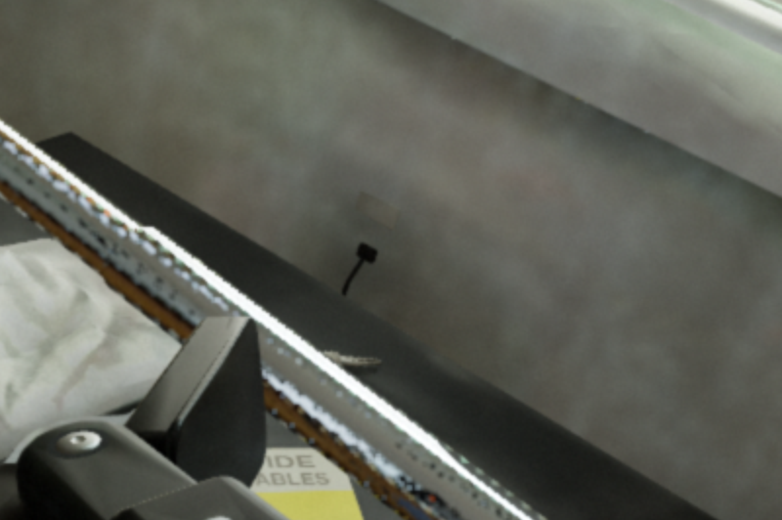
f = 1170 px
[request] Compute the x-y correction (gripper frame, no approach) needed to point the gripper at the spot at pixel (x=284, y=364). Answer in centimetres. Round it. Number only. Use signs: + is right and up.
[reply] -7, -5
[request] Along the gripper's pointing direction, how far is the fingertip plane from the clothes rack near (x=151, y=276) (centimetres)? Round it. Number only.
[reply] 12
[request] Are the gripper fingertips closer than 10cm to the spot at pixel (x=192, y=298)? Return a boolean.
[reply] False
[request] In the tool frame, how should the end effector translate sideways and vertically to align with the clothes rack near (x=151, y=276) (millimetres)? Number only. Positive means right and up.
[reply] -104, -32
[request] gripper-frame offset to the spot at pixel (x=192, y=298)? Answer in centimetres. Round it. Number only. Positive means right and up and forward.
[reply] -9, -4, 12
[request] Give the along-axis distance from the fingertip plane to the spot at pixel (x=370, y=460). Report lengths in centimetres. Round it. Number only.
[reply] 9
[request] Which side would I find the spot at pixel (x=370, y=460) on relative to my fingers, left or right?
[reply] left
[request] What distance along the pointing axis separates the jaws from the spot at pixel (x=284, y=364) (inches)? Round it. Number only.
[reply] 4
